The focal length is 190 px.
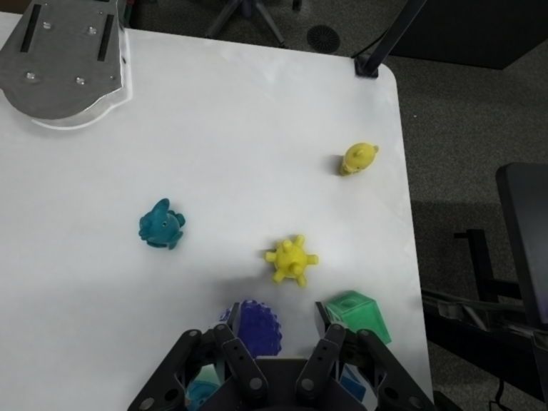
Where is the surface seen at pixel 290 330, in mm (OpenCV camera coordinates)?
(25, 188, 290)

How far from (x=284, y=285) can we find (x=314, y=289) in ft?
0.159

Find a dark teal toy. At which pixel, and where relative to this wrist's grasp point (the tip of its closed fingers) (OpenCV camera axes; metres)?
[160, 227], offset (-0.146, -0.076, 0.047)

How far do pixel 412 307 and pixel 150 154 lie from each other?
0.498 meters

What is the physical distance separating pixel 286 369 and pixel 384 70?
1.741 ft

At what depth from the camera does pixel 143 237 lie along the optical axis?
236 millimetres

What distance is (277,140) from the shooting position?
0.347 meters

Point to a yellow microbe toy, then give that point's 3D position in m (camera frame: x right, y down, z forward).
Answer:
[287,260], at (0.019, 0.073, 0.258)

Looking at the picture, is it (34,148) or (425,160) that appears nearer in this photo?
(34,148)

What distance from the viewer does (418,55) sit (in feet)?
4.081

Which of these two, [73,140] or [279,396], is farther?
[73,140]

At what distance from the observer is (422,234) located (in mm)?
1036

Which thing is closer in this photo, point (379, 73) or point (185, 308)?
point (185, 308)

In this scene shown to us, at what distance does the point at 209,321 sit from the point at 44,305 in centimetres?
22.0

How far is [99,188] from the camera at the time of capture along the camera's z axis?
0.297 metres

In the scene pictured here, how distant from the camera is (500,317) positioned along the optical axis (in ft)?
0.836

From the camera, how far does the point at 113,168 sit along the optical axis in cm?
30.5

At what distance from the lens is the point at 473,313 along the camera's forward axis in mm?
268

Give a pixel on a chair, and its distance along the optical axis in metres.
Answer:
(224,16), 1.015 metres

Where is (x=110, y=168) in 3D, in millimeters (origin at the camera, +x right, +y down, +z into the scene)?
(-257, -59, 305)
